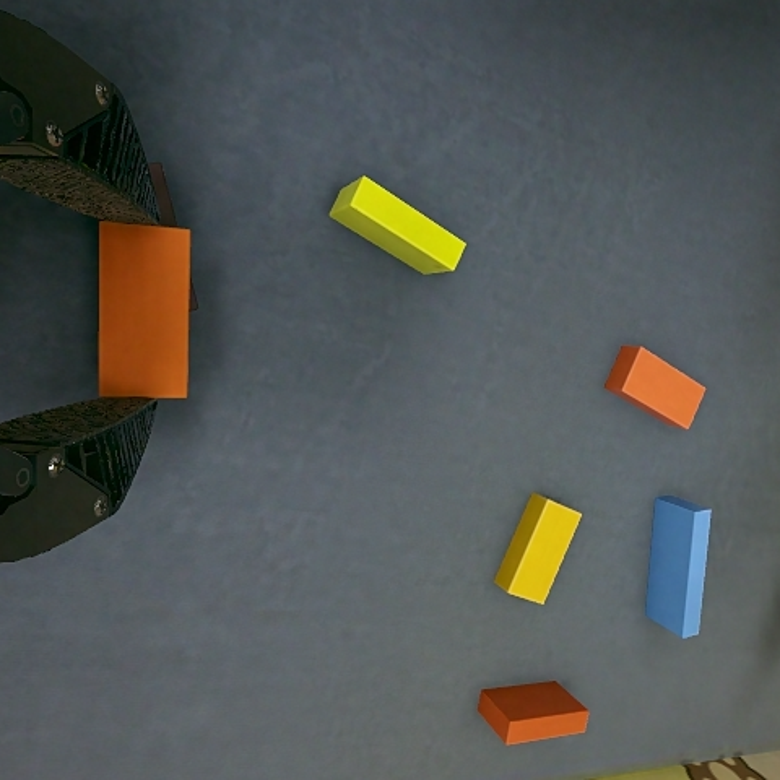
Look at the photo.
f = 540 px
<question>Estimate the distance from the camera to the blue block at column 675, row 574. Use a full sentence.</question>
<answer>Relative to the camera, the blue block at column 675, row 574 sits at a depth of 34.2 centimetres.</answer>
<question>How far is it from the fingertips to the red-orange block at column 541, row 701? Use a full sentence.</question>
<answer>Measured at the fingertips, my distance to the red-orange block at column 541, row 701 is 30.9 centimetres.</answer>
<question>How far to the side of the end effector does the yellow block at column 423, row 244 lie? Use a full sentence.</question>
<answer>The lateral shift required before the jaws line up with the yellow block at column 423, row 244 is 10.0 centimetres right.</answer>
<question>From the wrist camera view, how far is the golden yellow block at column 535, row 541 from the fingertips? Use a full sentence.</question>
<answer>Measured at the fingertips, my distance to the golden yellow block at column 535, row 541 is 23.7 centimetres.</answer>
<question>What translation, sideways and vertical only, points the jaws at the blue block at column 675, row 574? Use a full sentence.</question>
<answer>Centering the claw on the blue block at column 675, row 574 means moving it 26.5 centimetres right and 16.0 centimetres down.</answer>
<question>Which vertical way does the arm shift, in its camera's picture, to aim straight at the yellow block at column 423, row 244? Use a full sentence.</question>
<answer>For pointing at the yellow block at column 423, row 244, the required shift in the wrist image is up.</answer>
<question>From the fingertips, how far forward (along the gripper axis) is the yellow block at column 423, row 244? Use a full sentence.</question>
<answer>Looking down the gripper's axis, the fingertips are behind the yellow block at column 423, row 244 by 5.7 centimetres.</answer>
